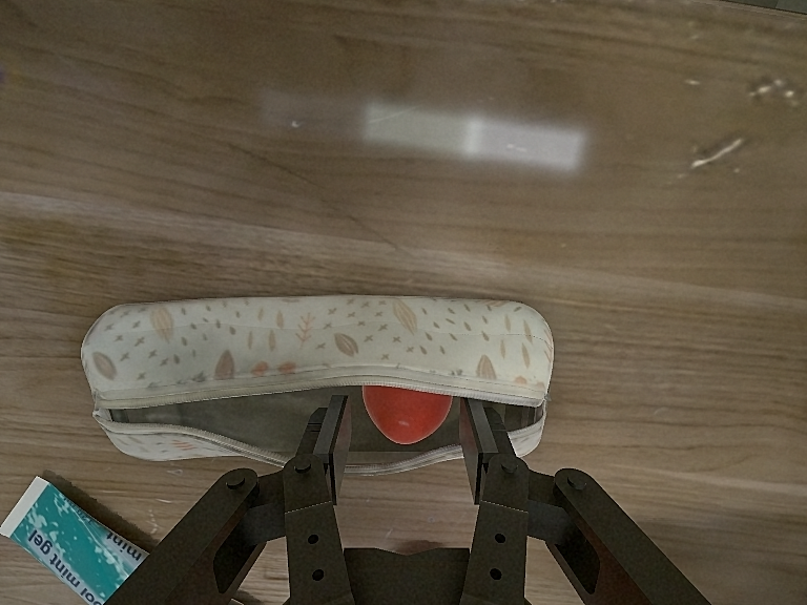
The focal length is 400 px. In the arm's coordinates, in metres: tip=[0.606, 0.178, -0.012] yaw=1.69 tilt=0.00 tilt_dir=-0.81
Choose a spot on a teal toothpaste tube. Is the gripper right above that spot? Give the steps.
Teal toothpaste tube: at (96, 569)
Where the gripper would land: (405, 376)
Error right in the picture ~ -0.168 m
Error up in the picture ~ -0.111 m
Picture right, in the arm's axes = (cos(yaw), sin(yaw)) = (cos(1.69), sin(1.69)) = (-0.119, 0.993)
Picture up, in the arm's axes = (-sin(yaw), cos(yaw)) = (-0.993, -0.119)
Move = error right * picture right + error up * picture up = -0.168 * (-0.119, 0.993) + (-0.111) * (-0.993, -0.119) = (0.130, -0.154) m
New position = tip + move = (0.606, 0.178) + (0.130, -0.154) = (0.736, 0.024) m
Distance to move = sqrt(0.130**2 + (-0.154)**2) = 0.202 m
Lined up (within 0.02 m)? 0.202 >= 0.02, so no
